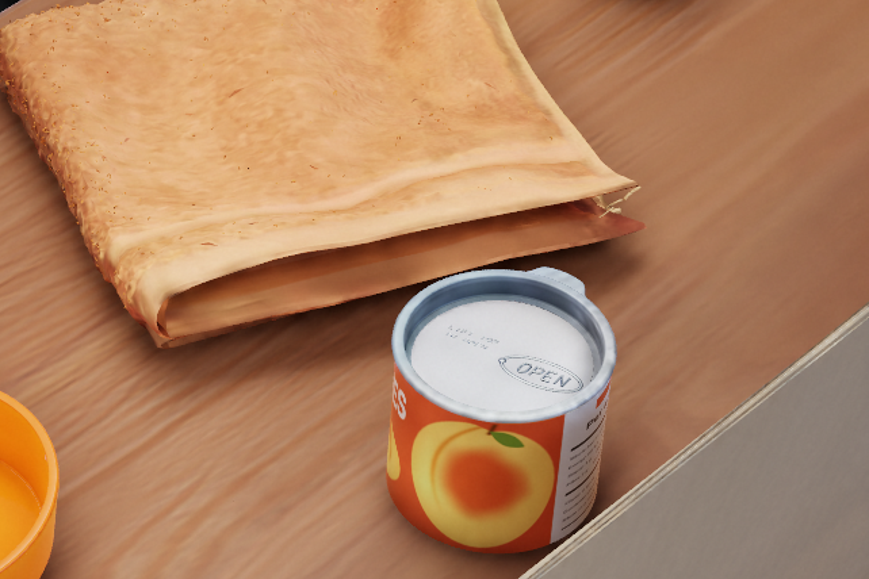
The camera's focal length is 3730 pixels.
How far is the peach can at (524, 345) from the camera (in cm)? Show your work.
Real size ≈ 6.6 cm
Endpoints: (392, 351), (615, 341)
Apparent size = √((615 − 392)² + (351 − 341)²) = 223 px
Distance from the camera = focal length × real size / apparent size = 3730 × 6.6 / 223 = 110.4 cm
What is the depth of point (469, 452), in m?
1.088
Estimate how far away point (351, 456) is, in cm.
114.6
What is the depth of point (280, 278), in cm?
117.8
